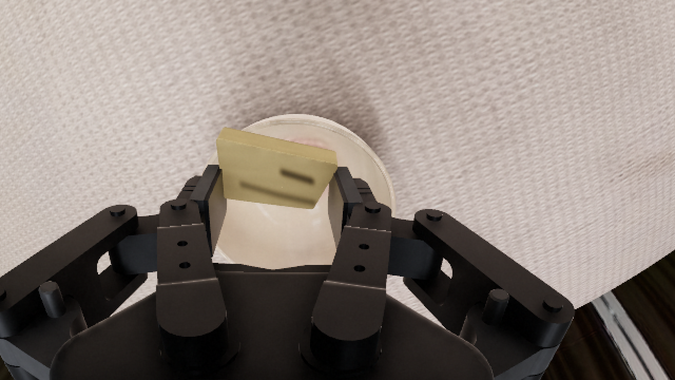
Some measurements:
### How much jaw opening does the pale yellow block seen at 288,169 require in cm?
2.6 cm.

### Before I go further, how long is the pale yellow block seen at 288,169 in cm?
4.3 cm.

